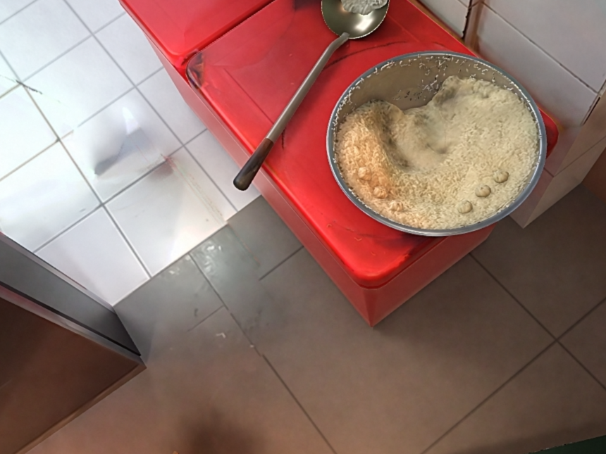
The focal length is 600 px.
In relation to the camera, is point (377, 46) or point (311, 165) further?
point (377, 46)

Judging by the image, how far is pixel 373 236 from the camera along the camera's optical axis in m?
1.097

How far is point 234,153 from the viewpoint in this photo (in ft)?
5.360

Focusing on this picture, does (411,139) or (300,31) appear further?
(300,31)

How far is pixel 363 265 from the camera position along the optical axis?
1.079 metres

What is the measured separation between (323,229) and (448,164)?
25.0cm

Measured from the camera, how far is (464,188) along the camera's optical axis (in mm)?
1052

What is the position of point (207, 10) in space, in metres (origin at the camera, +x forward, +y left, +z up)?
(1.346, 0.216, 0.492)

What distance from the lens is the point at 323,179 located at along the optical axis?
3.778 ft

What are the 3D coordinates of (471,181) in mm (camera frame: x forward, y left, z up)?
(1048, -287, 79)

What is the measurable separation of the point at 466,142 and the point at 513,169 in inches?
4.14

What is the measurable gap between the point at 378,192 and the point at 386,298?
1.283ft

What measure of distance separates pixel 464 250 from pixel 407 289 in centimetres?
20.1

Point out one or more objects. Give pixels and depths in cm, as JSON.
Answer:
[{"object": "large steel bowl", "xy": [412, 89], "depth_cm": 114.7}, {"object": "long ladle", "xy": [351, 3], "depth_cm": 128.0}]

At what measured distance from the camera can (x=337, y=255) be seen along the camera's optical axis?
110.0cm

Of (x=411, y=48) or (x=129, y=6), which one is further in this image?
(x=129, y=6)

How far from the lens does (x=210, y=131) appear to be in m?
1.850

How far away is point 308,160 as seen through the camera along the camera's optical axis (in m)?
1.170
